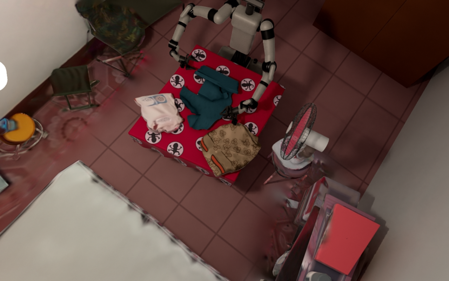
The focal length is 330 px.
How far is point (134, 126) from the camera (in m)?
2.40
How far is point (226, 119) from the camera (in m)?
2.49
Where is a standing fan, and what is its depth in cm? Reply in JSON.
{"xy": [296, 157], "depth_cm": 240.7}
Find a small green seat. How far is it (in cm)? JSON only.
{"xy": [63, 85], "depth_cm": 272.5}
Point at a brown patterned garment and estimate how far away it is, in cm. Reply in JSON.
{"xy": [233, 148], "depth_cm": 238.5}
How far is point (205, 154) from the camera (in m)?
2.31
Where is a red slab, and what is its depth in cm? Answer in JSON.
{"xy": [329, 251], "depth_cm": 196.9}
